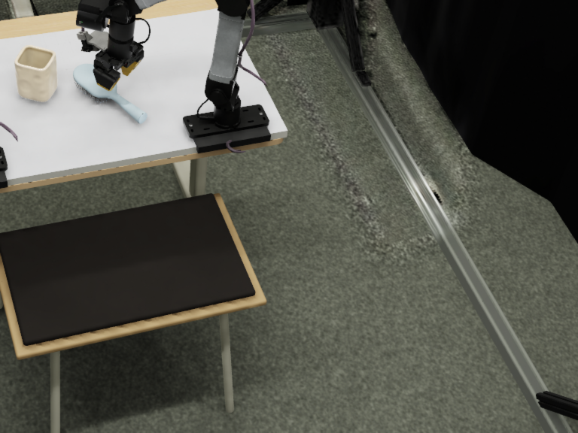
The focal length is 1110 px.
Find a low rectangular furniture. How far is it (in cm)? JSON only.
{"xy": [52, 309], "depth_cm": 252.9}
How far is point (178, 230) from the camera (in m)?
2.731
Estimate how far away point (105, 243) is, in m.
2.679
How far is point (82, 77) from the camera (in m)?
2.669
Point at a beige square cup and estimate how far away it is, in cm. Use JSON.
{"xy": [32, 77], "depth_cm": 259.8}
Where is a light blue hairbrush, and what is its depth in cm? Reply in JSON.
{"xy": [80, 76], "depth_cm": 267.0}
